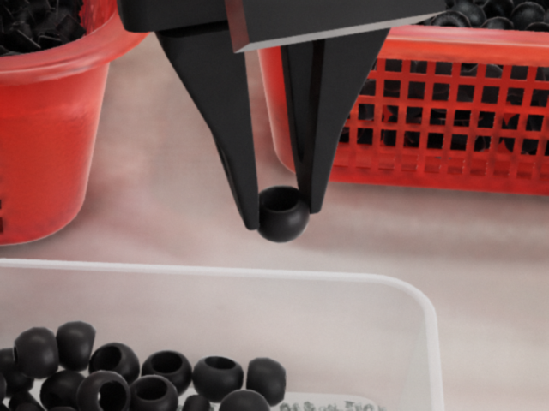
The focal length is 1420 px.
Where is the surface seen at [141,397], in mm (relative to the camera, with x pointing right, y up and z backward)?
(-45, -65, -479)

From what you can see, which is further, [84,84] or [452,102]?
[452,102]

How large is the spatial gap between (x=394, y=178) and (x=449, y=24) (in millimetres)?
68

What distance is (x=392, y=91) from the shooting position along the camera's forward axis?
0.572 metres

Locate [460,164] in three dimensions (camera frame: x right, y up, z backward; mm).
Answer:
(81, 18, -617)

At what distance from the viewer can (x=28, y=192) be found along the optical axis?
1.783 ft

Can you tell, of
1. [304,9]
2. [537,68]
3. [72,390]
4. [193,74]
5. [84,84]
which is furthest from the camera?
[537,68]

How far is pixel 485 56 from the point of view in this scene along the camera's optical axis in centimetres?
52.8

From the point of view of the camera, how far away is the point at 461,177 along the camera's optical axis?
0.595 metres

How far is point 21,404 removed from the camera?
468mm

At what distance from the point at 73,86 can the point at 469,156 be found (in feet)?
0.556

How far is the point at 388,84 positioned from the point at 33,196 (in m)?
0.147

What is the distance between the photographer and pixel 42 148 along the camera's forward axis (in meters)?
0.530

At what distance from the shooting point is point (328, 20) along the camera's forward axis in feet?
0.956

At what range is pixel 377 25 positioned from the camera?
30.2cm

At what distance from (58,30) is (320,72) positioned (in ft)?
0.804

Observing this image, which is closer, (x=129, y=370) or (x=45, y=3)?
(x=129, y=370)
